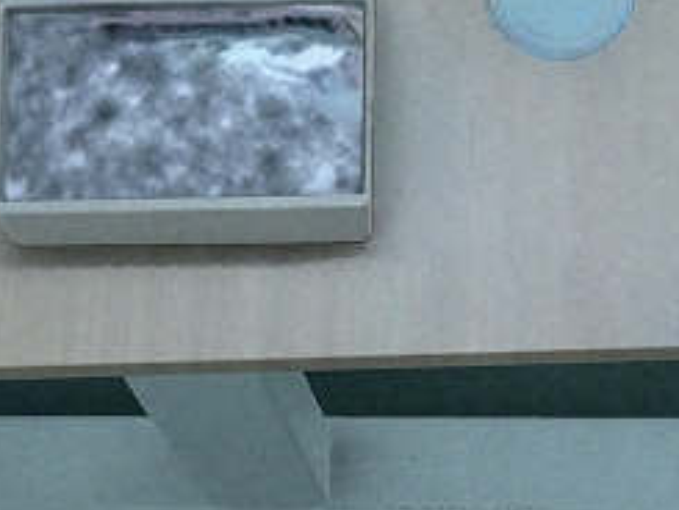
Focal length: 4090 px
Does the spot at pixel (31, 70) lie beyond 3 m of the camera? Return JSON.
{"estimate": false}
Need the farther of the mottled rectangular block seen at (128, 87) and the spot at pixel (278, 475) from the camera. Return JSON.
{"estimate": "spot at pixel (278, 475)"}
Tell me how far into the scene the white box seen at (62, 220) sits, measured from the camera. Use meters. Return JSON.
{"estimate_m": 1.98}
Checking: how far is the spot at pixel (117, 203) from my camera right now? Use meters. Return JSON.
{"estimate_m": 1.97}
